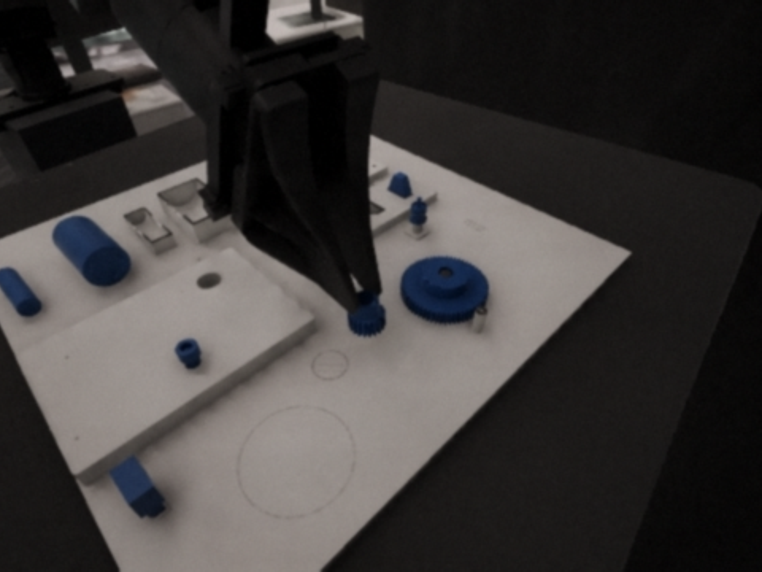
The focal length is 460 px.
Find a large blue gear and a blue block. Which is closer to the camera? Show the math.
Large blue gear: at (438, 301), depth ≈ 31.3 cm
Blue block: at (123, 474), depth ≈ 21.0 cm
Comparison: 21.0 < 31.3
Answer: blue block
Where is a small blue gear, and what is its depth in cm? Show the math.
Pixel: (369, 320)
Edge pixels: (366, 291), (366, 336)
Size in pixels = 336 − 291 = 45 px
Physical size ≈ 2.6 cm
Distance from the camera = focal length × physical size / size in pixels = 460 × 2.6 / 45 = 26.6 cm
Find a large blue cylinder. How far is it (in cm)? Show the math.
Pixel: (88, 245)
Edge pixels: (61, 220), (120, 279)
Size in pixels = √((120 − 61)² + (279 − 220)²) = 83 px
Physical size ≈ 6.4 cm
Distance from the camera = focal length × physical size / size in pixels = 460 × 6.4 / 83 = 35.5 cm
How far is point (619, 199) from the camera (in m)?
0.432
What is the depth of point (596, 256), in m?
0.361
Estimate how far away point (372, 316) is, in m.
0.258
